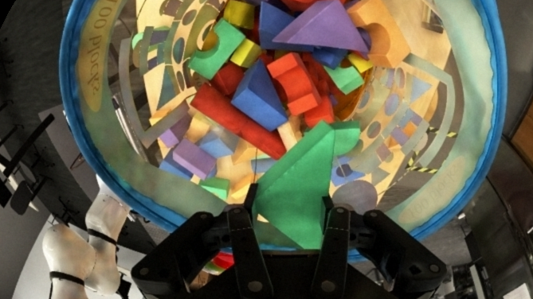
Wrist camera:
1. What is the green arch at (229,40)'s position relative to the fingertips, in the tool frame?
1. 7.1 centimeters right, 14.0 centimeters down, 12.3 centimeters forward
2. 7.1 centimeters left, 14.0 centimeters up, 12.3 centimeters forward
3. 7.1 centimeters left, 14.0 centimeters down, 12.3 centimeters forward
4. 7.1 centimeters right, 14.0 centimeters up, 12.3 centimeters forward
2. 7.1 centimeters left, 14.0 centimeters up, 12.3 centimeters forward
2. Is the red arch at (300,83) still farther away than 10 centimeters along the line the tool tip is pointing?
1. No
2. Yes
2. Yes
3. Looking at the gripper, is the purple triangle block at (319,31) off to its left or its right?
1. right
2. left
1. right
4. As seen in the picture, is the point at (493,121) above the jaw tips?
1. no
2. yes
2. yes
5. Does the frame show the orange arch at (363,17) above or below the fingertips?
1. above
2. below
1. above
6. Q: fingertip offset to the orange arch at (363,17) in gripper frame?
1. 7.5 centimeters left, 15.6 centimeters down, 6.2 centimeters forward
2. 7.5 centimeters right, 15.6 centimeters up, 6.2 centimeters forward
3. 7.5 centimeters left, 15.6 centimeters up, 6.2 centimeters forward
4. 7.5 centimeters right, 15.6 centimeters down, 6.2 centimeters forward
2. 7.5 centimeters right, 15.6 centimeters up, 6.2 centimeters forward
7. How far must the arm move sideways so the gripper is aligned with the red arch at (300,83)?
1.9 centimeters right
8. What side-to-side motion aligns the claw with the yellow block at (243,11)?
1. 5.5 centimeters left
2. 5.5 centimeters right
1. 5.5 centimeters left
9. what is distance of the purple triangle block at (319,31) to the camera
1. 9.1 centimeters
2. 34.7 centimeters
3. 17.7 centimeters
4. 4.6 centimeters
3. 17.7 centimeters
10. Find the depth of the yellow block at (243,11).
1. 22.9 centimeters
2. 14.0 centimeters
1. 22.9 centimeters
